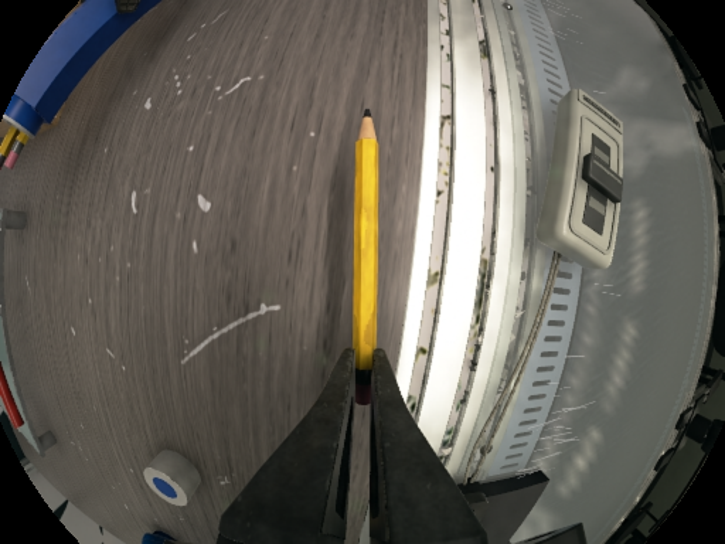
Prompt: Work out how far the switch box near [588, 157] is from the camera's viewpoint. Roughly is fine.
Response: The distance from the camera to the switch box near [588, 157] is 10 centimeters.

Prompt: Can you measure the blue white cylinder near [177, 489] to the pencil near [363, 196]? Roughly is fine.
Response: The actual distance between the blue white cylinder near [177, 489] and the pencil near [363, 196] is close to 22 centimeters.

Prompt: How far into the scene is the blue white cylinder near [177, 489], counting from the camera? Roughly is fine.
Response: The range from the camera to the blue white cylinder near [177, 489] is 11 centimeters.

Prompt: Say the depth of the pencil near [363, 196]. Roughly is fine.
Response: The range from the camera to the pencil near [363, 196] is 9 centimeters.

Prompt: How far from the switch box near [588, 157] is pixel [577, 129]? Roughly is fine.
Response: The real-world distance between pixel [577, 129] and the switch box near [588, 157] is approximately 2 centimeters.

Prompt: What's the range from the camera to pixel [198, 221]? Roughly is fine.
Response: By my estimate, pixel [198, 221] is 13 centimeters from the camera.

